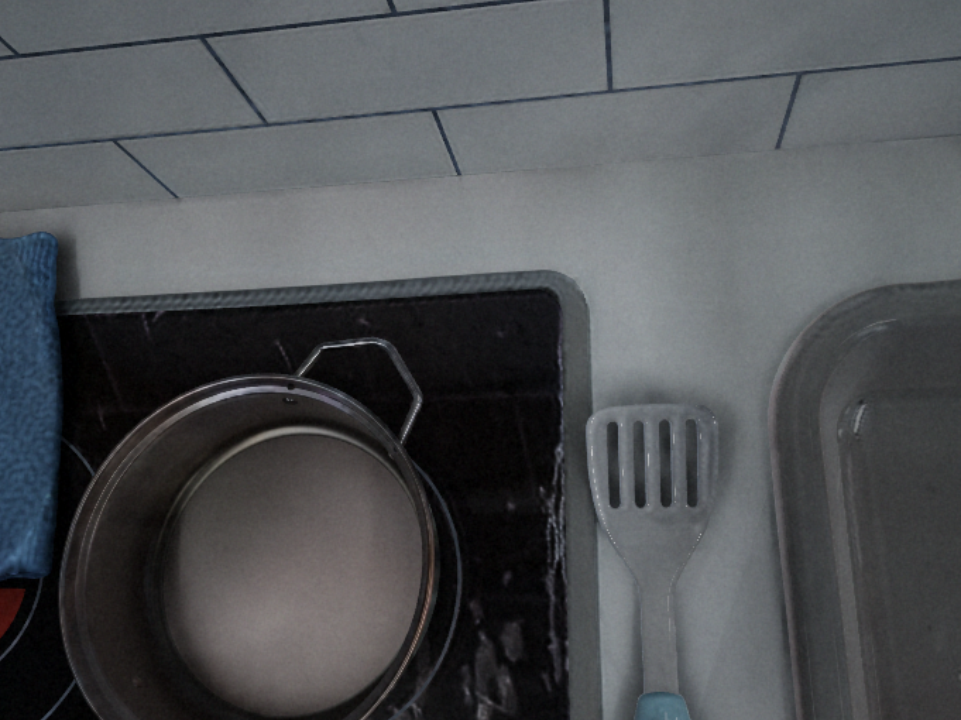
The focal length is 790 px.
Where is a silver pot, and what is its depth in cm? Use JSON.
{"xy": [266, 628], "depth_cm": 22.3}
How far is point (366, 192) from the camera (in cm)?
26.2
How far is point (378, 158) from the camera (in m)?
0.25
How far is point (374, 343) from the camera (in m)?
0.21
